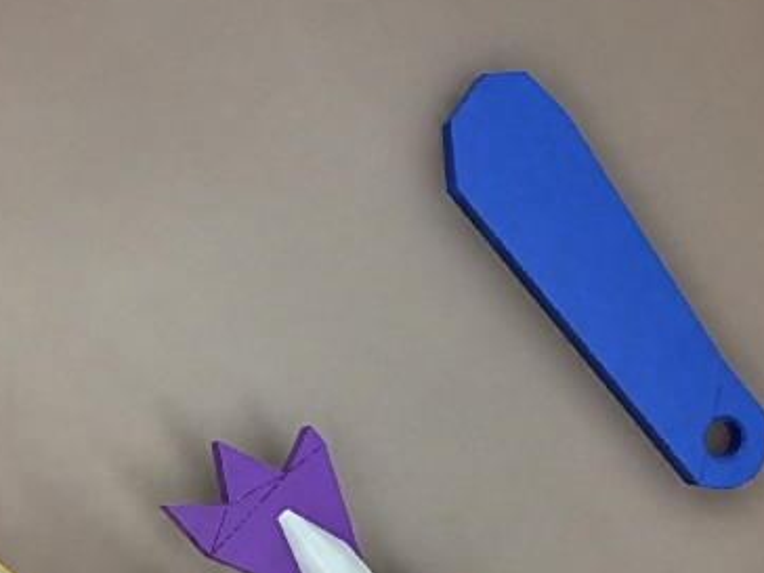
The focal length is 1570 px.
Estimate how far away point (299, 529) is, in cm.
31.8
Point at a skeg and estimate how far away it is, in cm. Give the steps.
Location: (576, 244)
Edge pixels: (461, 97), (762, 465)
Apparent size = √((762 − 461)² + (465 − 97)²) = 475 px
Real size ≈ 11.1 cm
Distance from the camera = focal length × real size / apparent size = 1570 × 11.1 / 475 = 36.7 cm
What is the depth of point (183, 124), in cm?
34.5
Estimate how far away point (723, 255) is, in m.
0.374
